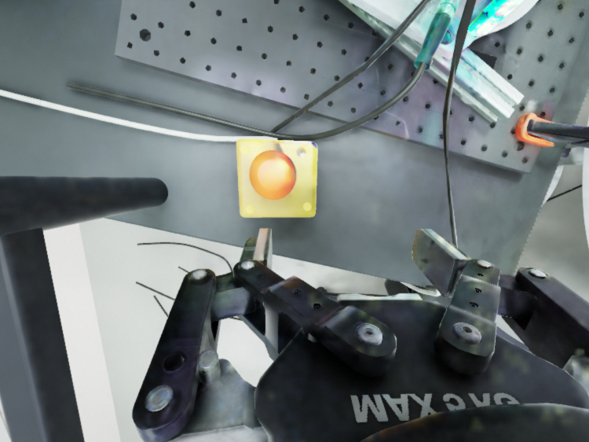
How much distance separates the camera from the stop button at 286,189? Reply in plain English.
The distance from the camera to the stop button at 286,189 is 21 cm.
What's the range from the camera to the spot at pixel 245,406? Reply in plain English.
From the viewpoint of this photo, the spot at pixel 245,406 is 6 cm away.
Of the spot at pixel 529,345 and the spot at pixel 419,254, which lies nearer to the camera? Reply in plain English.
Comparing the spot at pixel 529,345 with the spot at pixel 419,254, the nearer to the camera is the spot at pixel 529,345.
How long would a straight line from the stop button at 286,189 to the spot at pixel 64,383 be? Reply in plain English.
The distance separating the stop button at 286,189 and the spot at pixel 64,383 is roughly 19 cm.
